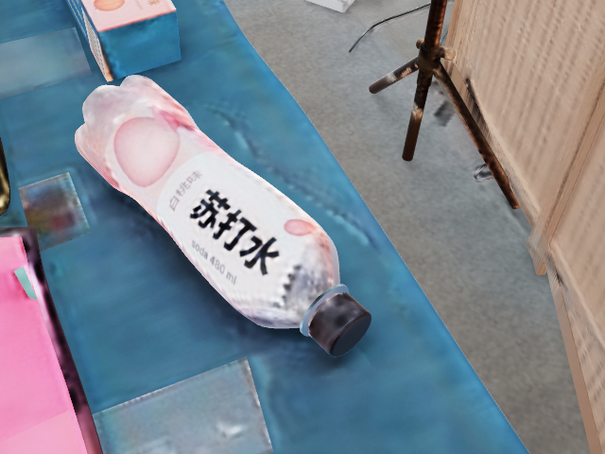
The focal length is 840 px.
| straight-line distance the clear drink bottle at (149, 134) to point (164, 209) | 4.5 cm |
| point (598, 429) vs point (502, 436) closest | point (502, 436) |
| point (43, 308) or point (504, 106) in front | point (43, 308) |
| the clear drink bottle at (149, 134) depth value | 46.6 cm |
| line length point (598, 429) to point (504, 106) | 57.5 cm |
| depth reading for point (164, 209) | 45.4 cm |
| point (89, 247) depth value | 48.8 cm |
